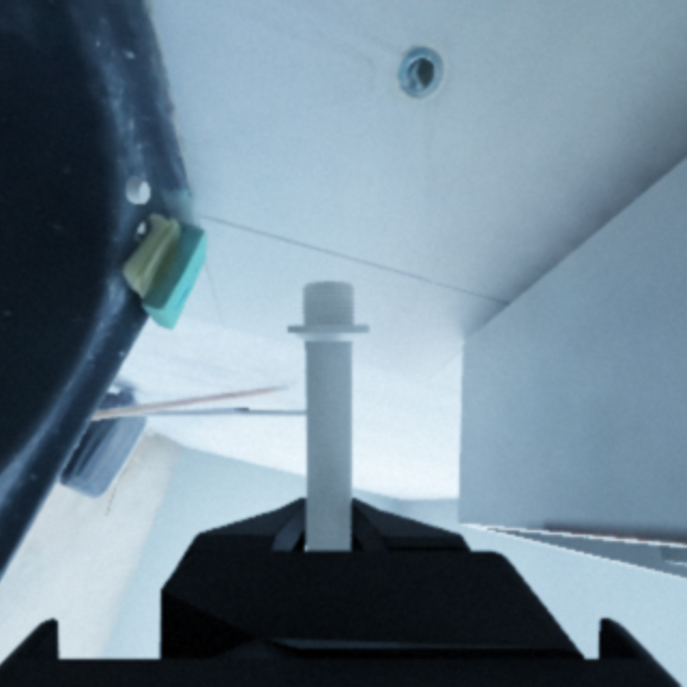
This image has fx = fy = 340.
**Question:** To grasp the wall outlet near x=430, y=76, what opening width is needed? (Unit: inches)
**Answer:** roughly 1.6 in

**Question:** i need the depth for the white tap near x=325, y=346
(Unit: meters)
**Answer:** roughly 0.124 m

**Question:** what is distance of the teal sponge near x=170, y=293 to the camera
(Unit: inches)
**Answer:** roughly 14.5 in

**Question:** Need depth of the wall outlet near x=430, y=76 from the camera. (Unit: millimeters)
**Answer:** roughly 278 mm

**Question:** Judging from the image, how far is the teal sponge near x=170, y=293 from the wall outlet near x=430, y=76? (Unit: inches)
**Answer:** roughly 12.6 in

